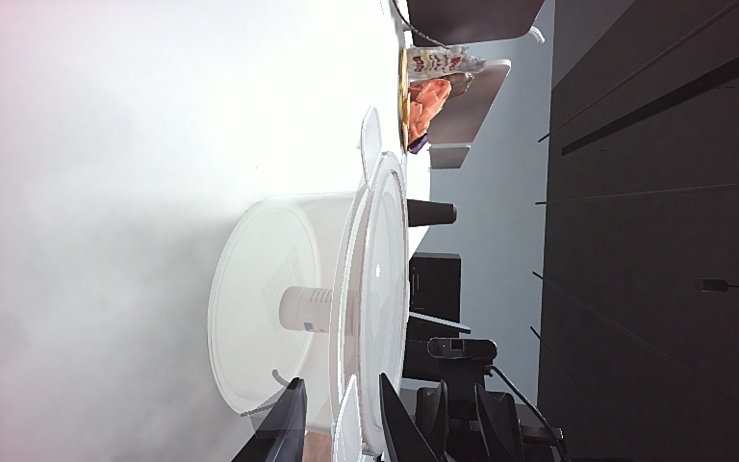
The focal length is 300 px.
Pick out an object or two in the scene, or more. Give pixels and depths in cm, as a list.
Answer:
- dark flask (441,216): 86.9 cm
- printed plastic bag (436,57): 84.5 cm

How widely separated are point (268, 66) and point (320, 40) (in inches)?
4.33

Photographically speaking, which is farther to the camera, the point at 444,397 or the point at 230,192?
the point at 444,397

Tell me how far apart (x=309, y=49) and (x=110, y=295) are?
235mm

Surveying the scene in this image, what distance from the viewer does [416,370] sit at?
1699 mm

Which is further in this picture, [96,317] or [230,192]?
[230,192]

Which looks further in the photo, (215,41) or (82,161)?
(215,41)

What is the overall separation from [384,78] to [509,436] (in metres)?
0.591

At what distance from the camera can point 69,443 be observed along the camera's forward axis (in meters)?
0.093

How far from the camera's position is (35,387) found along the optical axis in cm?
8.5

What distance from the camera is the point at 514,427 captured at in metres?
0.285

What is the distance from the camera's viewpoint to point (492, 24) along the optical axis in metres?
0.835

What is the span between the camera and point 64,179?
91 millimetres

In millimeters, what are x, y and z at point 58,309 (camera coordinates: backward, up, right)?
(-90, -23, -92)

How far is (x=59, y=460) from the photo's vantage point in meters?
0.091

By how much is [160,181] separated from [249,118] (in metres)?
0.074

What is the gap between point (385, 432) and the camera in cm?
7.5

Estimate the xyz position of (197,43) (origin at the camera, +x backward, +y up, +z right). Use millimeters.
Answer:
(-139, 85, -78)
